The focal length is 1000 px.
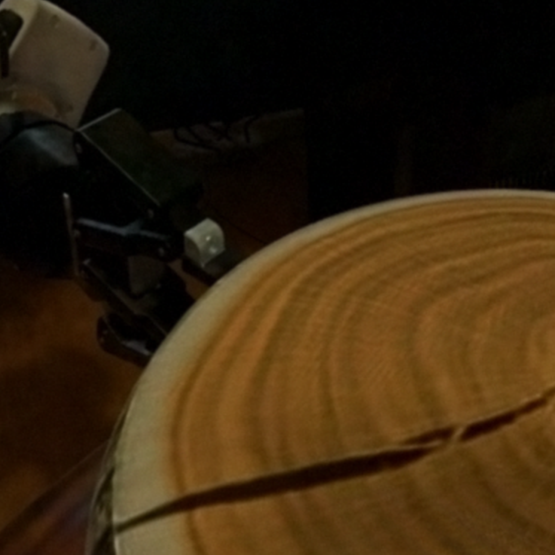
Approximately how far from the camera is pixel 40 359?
1.269 m

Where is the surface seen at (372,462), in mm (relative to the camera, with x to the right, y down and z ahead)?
(33, 63, 340)

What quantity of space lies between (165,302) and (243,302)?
10.4 centimetres

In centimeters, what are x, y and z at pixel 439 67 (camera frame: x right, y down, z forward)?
(15.7, -20.2, 96.4)

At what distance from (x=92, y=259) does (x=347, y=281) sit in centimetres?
14.8

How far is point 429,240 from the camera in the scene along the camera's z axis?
44.1 centimetres

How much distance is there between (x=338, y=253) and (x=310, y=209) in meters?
1.051

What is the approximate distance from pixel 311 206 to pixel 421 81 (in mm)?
476

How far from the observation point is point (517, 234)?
0.447m

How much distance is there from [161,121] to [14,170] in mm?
1162

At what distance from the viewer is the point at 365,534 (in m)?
0.317

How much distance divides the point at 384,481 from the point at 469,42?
719 mm

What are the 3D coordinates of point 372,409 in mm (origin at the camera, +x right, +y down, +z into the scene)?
(34, 48, 359)

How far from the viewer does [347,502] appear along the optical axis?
326 mm

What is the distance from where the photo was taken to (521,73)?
3.041ft

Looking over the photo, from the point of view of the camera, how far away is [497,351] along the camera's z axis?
0.385 meters

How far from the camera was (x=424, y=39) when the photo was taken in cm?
98.9

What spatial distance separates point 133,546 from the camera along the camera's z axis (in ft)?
1.044
